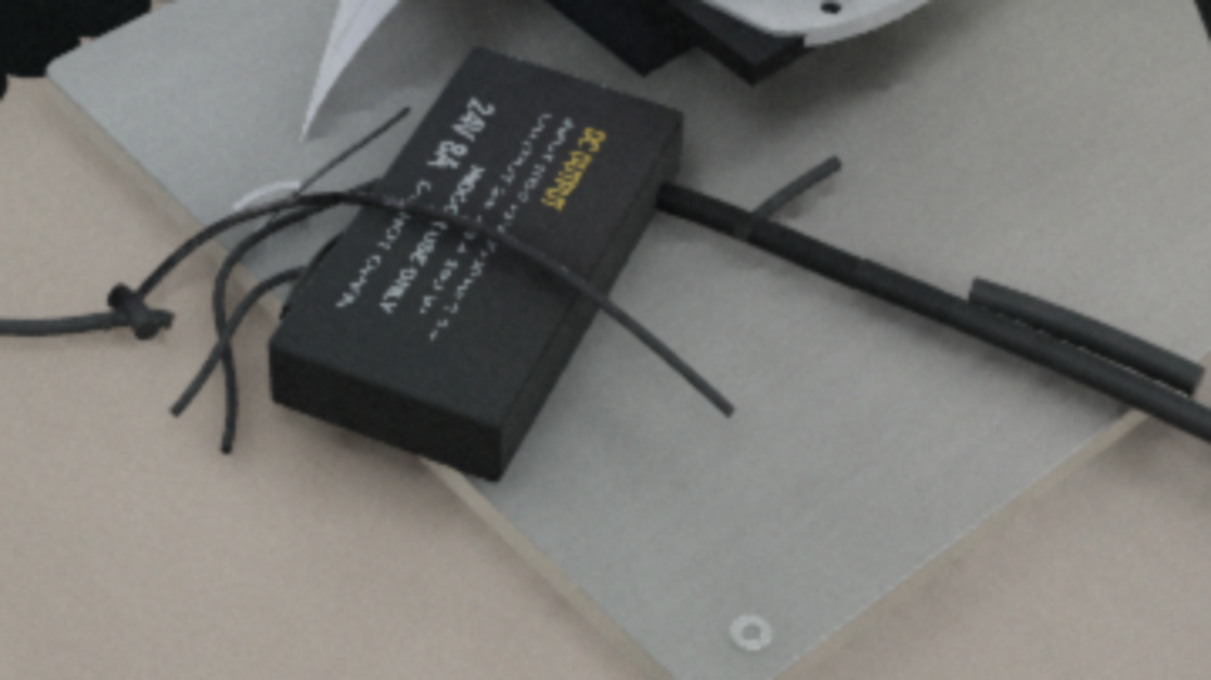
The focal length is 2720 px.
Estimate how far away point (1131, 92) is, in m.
1.108
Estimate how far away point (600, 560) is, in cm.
92.5
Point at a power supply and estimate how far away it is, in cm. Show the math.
Pixel: (465, 378)
Edges: (306, 283), (544, 403)
Size in pixels = √((544 − 306)² + (403 − 283)²) = 267 px
Actual size ≈ 9.5 cm
Distance from the camera = focal length × actual size ÷ size in pixels = 2720 × 9.5 ÷ 267 = 96.8 cm
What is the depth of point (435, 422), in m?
0.936
